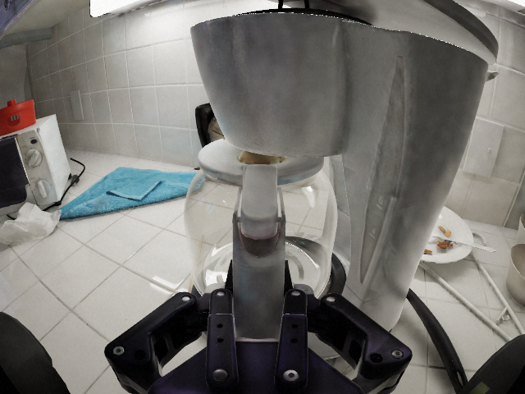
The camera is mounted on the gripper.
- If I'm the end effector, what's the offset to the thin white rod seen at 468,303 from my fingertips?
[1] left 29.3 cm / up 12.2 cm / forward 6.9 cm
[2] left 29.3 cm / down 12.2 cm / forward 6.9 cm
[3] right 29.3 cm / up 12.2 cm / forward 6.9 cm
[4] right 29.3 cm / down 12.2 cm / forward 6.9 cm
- [4]
